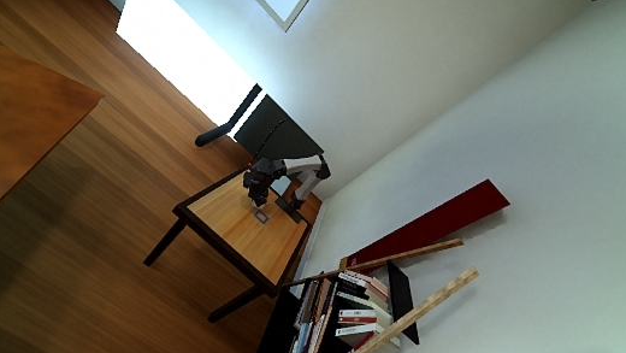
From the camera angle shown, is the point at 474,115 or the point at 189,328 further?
the point at 474,115

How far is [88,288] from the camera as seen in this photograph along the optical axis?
109.9cm

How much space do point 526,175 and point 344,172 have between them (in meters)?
1.724

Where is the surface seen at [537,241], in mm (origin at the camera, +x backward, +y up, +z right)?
(-711, -212, 738)

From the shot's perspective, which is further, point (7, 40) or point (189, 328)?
point (7, 40)

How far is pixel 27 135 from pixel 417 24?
2274mm

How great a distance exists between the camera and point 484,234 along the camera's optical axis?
873 mm

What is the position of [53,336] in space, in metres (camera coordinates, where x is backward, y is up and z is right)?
(-0.960, -0.626, -1.003)

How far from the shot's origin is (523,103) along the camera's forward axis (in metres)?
1.264

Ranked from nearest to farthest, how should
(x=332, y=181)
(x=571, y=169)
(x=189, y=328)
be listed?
(x=571, y=169) → (x=189, y=328) → (x=332, y=181)

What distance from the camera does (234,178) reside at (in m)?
1.302

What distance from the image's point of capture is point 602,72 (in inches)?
38.74

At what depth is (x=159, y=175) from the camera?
163.6 centimetres

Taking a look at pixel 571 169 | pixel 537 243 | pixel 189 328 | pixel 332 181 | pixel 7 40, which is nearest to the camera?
pixel 537 243

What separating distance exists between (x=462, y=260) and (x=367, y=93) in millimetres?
1667

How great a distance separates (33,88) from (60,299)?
2.763 feet

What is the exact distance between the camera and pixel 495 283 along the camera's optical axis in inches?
28.38

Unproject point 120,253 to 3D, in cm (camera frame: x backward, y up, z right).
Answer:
(-124.9, -39.9, -97.9)

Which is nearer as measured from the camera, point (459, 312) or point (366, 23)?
point (459, 312)

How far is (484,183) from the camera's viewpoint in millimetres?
962

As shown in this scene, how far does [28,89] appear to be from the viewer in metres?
0.836

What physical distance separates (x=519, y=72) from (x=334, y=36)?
1417 mm

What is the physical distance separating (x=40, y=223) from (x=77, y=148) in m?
0.479
